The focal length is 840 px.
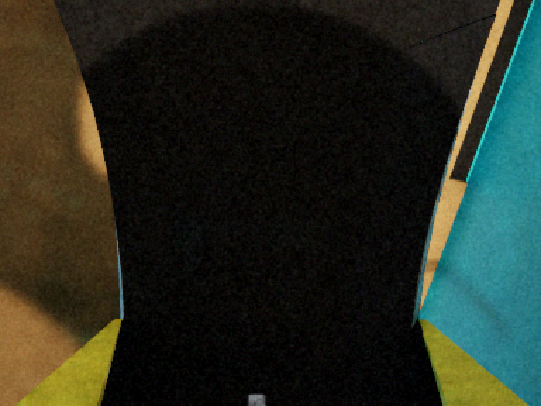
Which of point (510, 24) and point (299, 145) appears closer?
point (299, 145)

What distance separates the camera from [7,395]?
11.11 inches

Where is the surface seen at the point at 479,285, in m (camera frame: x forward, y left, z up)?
(0.252, -0.062, -0.025)

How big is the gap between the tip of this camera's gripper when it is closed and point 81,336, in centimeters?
14.1

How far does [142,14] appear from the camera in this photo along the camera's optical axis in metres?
0.13

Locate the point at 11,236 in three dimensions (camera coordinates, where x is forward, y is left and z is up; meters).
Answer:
(0.263, 0.081, -0.010)

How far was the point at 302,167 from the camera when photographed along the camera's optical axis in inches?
5.31

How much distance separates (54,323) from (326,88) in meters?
0.17

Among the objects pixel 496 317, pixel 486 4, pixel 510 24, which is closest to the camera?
pixel 486 4

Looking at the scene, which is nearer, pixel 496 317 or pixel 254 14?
pixel 254 14

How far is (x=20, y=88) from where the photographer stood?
248mm

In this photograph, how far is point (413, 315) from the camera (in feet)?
0.46

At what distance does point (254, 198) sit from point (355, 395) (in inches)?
1.61

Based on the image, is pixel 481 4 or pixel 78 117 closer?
pixel 481 4

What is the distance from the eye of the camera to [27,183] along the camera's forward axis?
0.26m

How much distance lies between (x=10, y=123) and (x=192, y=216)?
134 mm

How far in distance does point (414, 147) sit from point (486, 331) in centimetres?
12.5

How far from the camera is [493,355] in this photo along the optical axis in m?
0.23

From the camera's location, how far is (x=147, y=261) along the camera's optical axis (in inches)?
5.49

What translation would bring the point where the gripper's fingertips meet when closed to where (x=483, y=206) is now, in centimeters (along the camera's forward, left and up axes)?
(11.0, -6.7, 2.7)

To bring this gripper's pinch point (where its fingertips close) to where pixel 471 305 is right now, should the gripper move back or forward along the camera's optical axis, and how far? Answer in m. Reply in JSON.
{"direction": "forward", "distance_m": 0.102}

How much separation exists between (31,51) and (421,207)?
152 mm

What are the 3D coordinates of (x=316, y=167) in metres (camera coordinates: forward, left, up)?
(0.135, -0.007, 0.006)

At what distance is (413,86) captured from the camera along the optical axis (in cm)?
12.9

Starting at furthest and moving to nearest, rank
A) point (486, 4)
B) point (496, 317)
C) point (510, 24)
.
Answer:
point (510, 24) → point (496, 317) → point (486, 4)

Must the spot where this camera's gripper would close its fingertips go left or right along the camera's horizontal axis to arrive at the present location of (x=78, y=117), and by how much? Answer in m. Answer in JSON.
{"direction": "left", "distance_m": 0.057}
